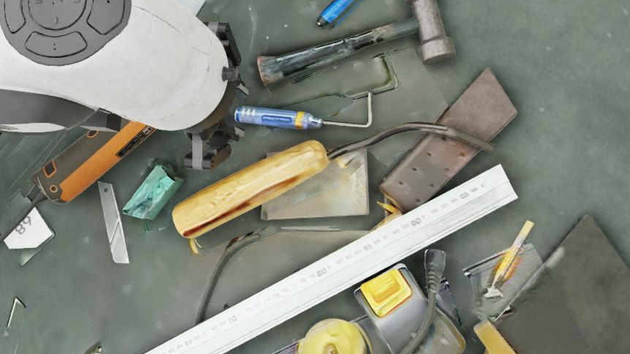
Prompt: So how long's the teal block located at (145, 197)? A rough figure will do.
Response: 6 centimetres

Prompt: How far off is the long metal ruler located at (386, 238) from the teal block located at (145, 197)? A rough figure will do.
Response: 24 centimetres

